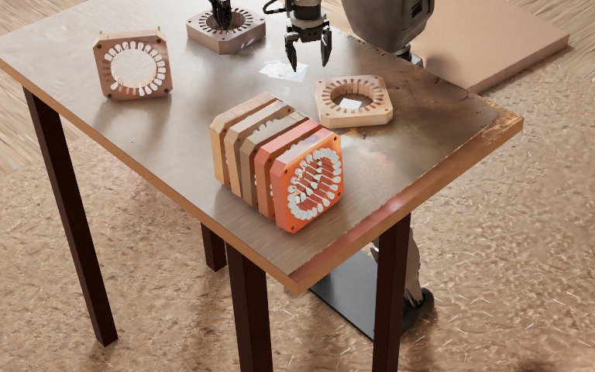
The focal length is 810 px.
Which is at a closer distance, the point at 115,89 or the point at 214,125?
the point at 214,125

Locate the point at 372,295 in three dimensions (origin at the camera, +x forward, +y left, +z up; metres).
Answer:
(2.234, -0.207, -0.303)

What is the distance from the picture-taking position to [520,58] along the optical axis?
3.068 meters

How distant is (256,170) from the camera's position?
1.184 m

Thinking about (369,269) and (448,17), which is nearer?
(369,269)

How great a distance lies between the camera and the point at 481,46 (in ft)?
10.245

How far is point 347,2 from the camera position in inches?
66.65

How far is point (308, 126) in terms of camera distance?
1209 mm

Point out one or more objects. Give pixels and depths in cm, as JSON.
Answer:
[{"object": "empty stator core", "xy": [373, 90], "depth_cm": 146.9}]

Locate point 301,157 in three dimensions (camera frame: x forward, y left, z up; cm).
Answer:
(116.1, -0.6, 4.1)

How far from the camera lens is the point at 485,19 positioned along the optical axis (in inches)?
128.43

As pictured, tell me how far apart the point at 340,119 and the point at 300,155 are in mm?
272

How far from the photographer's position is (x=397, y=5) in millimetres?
1585

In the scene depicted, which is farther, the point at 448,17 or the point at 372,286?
the point at 448,17

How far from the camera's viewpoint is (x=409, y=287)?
2061 millimetres

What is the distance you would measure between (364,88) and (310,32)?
14.8 cm

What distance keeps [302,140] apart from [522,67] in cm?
211.8

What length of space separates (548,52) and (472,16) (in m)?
0.337
